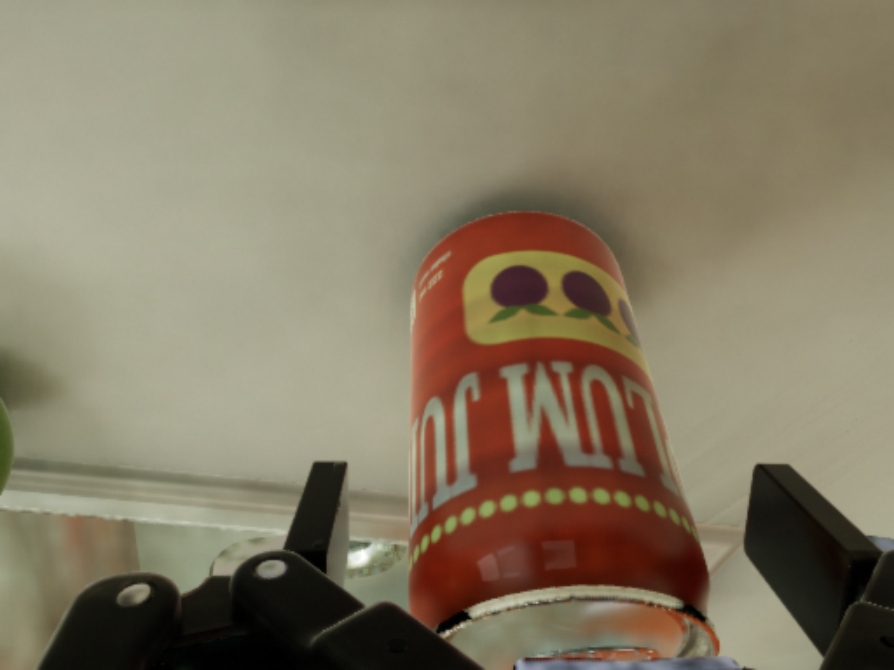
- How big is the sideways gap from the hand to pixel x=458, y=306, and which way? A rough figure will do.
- 2 centimeters to the left
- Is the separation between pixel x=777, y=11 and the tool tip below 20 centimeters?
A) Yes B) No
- A
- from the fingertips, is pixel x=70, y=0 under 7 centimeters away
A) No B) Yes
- A
